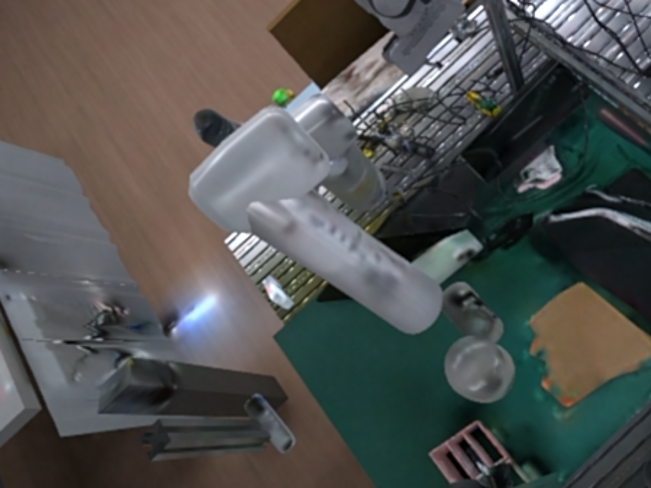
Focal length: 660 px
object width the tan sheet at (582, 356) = 0.2 m
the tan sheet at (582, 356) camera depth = 1.4 m
